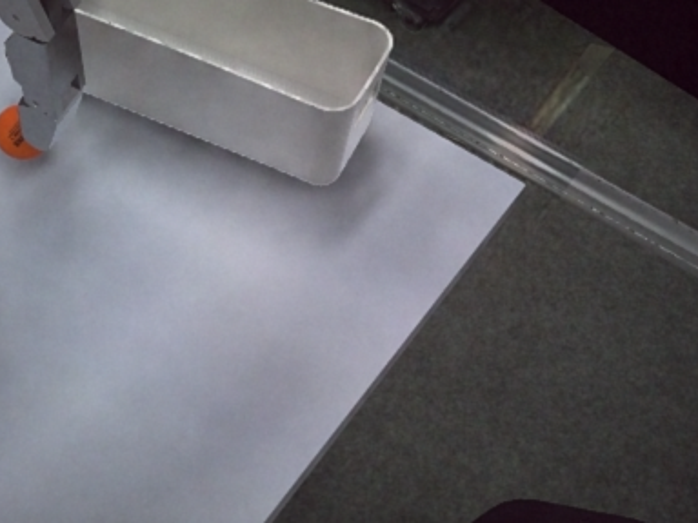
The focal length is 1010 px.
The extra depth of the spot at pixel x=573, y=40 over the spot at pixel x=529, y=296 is 0.35 meters.
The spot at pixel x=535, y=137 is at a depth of 1.75 meters.
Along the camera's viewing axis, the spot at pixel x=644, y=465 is 1.41 meters out.
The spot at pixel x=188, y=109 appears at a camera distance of 0.73 meters.
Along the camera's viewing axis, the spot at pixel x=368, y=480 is 1.36 meters out.
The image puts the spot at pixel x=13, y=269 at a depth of 0.69 meters.
